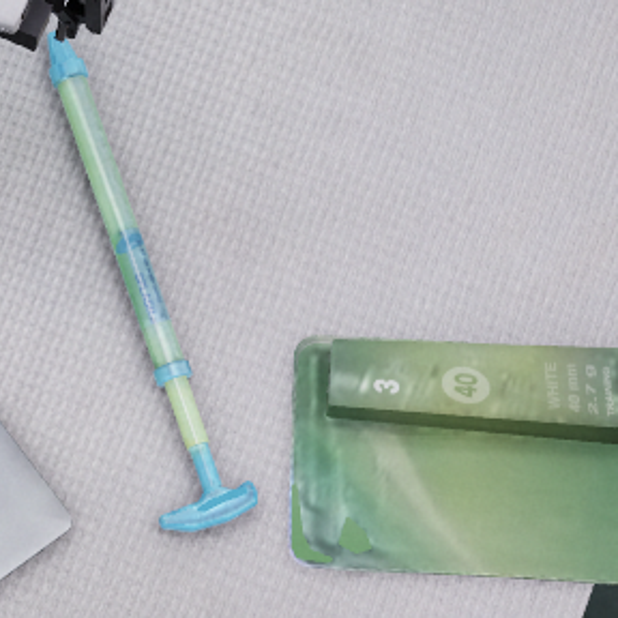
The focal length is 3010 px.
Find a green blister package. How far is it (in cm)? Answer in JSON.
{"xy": [483, 488], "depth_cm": 236.9}
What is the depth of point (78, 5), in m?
2.064
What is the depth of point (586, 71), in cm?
247.4
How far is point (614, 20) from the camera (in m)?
2.488
